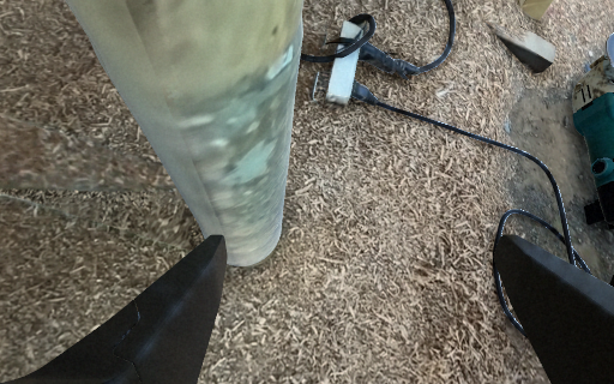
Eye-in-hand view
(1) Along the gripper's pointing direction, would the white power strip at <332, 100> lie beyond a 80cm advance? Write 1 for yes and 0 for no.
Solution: 0
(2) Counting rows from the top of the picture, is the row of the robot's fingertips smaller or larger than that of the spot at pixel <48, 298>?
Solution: smaller
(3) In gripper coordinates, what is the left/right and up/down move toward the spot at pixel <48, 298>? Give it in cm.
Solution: left 28.4cm, down 20.6cm
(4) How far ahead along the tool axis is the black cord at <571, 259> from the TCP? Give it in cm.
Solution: 22.3cm
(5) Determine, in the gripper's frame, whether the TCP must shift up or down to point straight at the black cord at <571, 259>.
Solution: down
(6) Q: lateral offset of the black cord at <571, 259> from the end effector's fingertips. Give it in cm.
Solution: right 28.9cm
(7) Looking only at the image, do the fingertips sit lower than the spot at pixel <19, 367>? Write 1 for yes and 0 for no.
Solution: 0
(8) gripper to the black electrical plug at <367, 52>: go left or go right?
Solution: right
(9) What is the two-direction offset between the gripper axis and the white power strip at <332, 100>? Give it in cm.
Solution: right 1.5cm, down 5.2cm
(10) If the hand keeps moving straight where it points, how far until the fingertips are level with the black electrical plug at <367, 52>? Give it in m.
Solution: 0.392m
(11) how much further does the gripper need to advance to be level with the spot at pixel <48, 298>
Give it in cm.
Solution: 16.8cm
